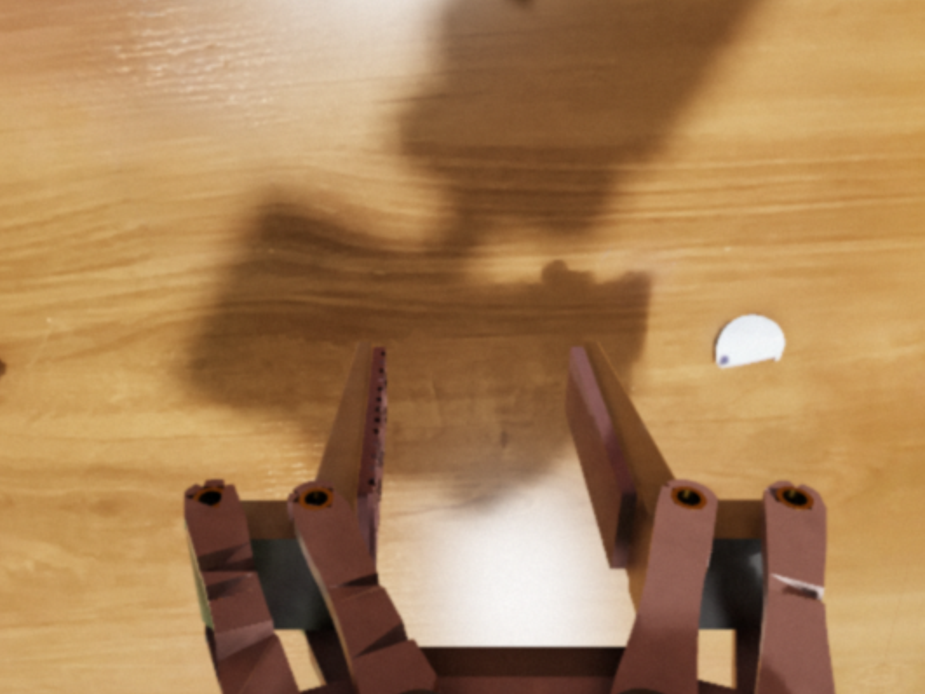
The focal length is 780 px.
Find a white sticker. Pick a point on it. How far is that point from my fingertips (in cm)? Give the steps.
Where the fingertips would meet: at (476, 375), depth ≈ 20.1 cm
White sticker: at (746, 339), depth ≈ 27.5 cm
Ahead = object depth − fingertip depth = 27.5 − 20.1 = 7.4 cm
Right of the fingertips ≈ 10.0 cm
Down from the fingertips ≈ -0.7 cm
Distance = √(ahead² + right² + down²) = √(7.4² + 10.0² + (-0.7)²) = 12.5 cm
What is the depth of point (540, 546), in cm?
32.7
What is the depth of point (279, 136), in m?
0.247
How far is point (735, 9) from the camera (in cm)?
22.9
